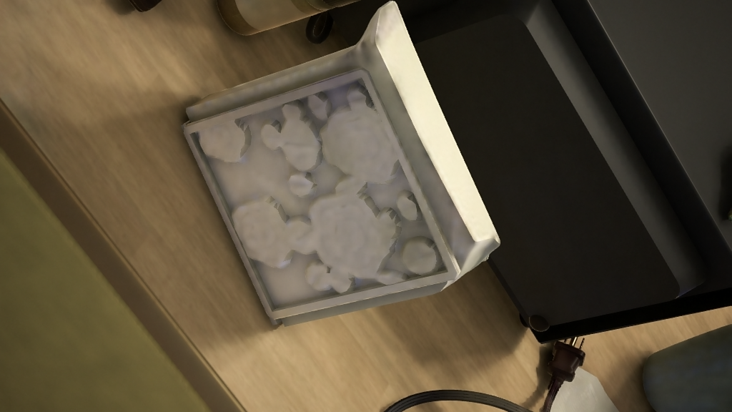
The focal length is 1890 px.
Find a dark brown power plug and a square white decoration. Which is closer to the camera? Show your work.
Dark brown power plug: at (565, 365), depth ≈ 143.9 cm
Square white decoration: at (328, 204), depth ≈ 116.3 cm
Depths: 116.3 < 143.9
Answer: square white decoration
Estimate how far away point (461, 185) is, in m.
1.12
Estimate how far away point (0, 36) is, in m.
1.11
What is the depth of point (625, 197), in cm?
126.3
